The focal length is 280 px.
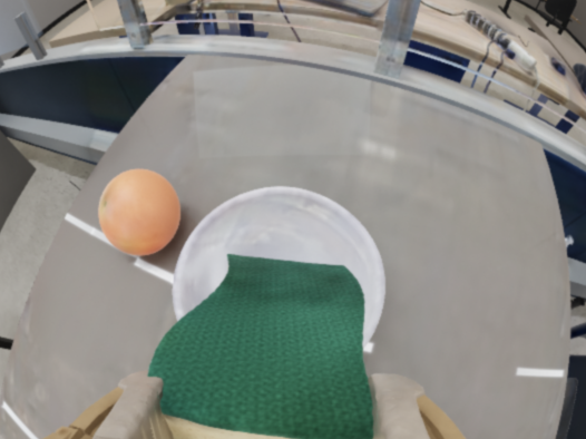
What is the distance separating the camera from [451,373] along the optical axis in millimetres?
190

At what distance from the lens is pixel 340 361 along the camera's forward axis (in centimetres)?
8.4

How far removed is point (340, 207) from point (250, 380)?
129mm

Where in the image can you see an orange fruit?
(130, 198)

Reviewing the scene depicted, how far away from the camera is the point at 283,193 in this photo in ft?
0.616

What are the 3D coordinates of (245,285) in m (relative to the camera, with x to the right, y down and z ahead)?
(-0.022, 0.032, 0.130)

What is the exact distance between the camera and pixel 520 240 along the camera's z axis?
0.245 metres

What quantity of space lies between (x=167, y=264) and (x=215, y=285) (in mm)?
67

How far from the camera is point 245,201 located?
7.30 inches

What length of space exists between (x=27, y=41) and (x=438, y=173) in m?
1.209

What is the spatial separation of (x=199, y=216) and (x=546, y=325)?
385mm

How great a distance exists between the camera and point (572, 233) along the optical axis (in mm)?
584

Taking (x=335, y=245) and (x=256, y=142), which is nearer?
(x=335, y=245)

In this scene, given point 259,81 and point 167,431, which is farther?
point 259,81

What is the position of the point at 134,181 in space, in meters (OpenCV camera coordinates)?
(-0.122, -0.029, 0.191)

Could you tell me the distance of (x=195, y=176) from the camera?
0.277 meters

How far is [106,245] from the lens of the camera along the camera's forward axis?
240 mm

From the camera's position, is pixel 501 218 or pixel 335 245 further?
pixel 501 218
